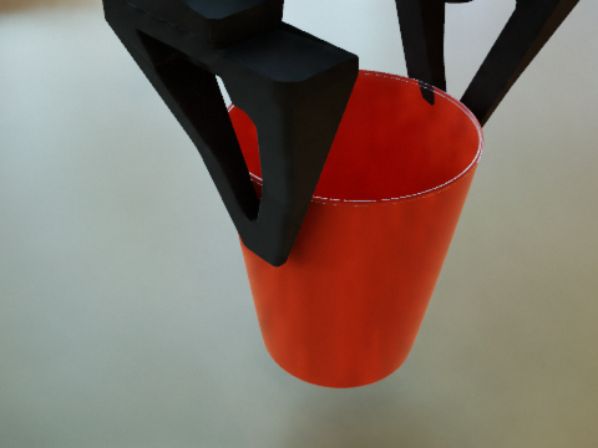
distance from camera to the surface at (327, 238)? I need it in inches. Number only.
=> 8.5
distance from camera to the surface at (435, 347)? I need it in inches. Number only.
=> 12.6
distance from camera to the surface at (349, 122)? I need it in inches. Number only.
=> 10.9
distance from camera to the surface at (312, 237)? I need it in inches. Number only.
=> 8.5
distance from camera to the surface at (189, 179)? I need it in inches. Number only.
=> 16.4
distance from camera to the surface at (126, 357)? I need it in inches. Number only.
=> 12.4
